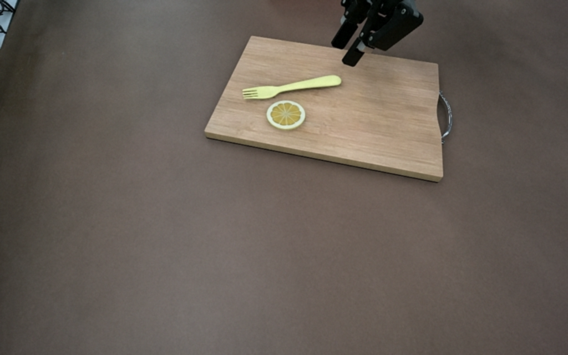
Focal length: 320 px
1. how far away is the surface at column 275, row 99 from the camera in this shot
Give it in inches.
About 19.3 inches
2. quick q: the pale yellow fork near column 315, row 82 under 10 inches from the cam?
No
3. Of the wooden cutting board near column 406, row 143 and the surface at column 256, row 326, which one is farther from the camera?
The wooden cutting board near column 406, row 143
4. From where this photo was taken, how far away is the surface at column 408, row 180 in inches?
About 16.9 inches
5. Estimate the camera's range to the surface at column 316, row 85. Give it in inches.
About 19.6 inches
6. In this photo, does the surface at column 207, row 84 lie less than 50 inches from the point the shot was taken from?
Yes
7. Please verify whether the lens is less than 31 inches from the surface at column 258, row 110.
Yes
